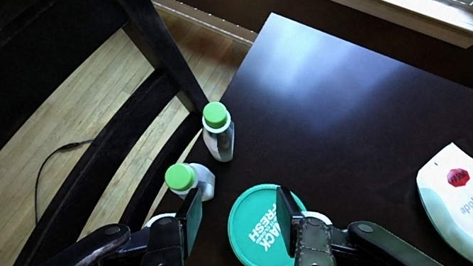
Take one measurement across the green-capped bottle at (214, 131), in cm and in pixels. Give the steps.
Real size ≈ 4.1 cm
Edges: (202, 131), (234, 131)
Size in pixels = 234 − 202 = 32 px
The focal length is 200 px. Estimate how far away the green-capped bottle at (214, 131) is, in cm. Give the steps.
Depth = focal length × real size ÷ size in pixels = 200 × 4.1 ÷ 32 = 25.6 cm
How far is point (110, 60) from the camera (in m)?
1.300
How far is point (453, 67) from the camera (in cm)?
90.6
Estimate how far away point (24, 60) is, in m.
0.162
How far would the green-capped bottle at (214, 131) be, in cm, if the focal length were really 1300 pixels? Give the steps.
Depth = focal length × real size ÷ size in pixels = 1300 × 4.1 ÷ 32 = 166.6 cm
